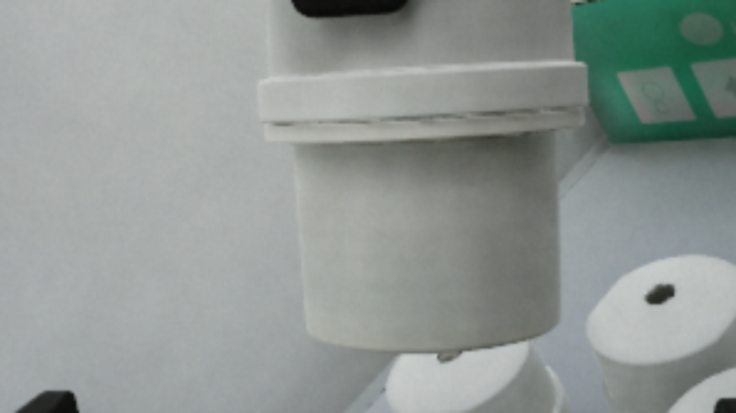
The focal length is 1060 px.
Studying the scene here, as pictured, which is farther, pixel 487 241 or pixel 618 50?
pixel 618 50

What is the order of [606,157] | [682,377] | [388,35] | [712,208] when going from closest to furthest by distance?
[388,35], [682,377], [712,208], [606,157]

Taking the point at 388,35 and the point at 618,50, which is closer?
the point at 388,35

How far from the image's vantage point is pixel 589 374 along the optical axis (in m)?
0.38

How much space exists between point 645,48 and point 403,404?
0.23 metres

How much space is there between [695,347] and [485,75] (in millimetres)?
155

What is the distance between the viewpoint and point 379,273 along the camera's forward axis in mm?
148

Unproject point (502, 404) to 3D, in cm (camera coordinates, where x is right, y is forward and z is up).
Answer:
(3.7, 29.3, -5.4)

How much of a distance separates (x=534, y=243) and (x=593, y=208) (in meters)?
0.33

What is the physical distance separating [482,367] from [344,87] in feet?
0.56

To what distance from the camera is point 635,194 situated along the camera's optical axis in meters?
0.47

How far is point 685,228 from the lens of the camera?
0.43 metres

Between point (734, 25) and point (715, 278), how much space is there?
180 mm

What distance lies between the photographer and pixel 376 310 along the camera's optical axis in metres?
0.15

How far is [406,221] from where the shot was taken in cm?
14.6

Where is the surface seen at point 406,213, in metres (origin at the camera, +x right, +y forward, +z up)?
(0.005, 0.146, -0.001)

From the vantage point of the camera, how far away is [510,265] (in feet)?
0.49

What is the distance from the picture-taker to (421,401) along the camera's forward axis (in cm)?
30.1

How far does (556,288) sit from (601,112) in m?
0.36

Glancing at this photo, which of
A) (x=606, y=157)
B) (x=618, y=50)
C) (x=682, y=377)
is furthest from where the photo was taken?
(x=606, y=157)

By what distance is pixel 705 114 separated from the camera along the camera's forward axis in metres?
0.47

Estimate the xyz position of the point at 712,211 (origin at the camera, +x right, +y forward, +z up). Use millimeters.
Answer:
(139, 427, -2)
